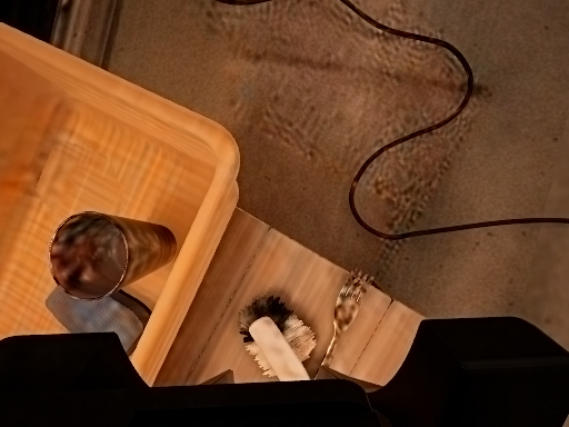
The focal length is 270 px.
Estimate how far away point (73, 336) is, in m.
0.044
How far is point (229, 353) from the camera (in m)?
0.309
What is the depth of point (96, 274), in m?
0.261
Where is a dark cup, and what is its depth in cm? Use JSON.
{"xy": [81, 264], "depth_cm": 25.4}
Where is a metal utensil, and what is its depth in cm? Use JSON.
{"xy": [342, 308], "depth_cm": 29.0}
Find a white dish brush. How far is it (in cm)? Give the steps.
Pixel: (285, 336)
Edges: (244, 309), (305, 370)
Apparent span = √((305 − 244)² + (370 − 309)²) = 86 px
Physical span ≈ 8.6 cm
Depth = focal length × physical span ÷ apparent span = 270 × 8.6 ÷ 86 = 27.0 cm
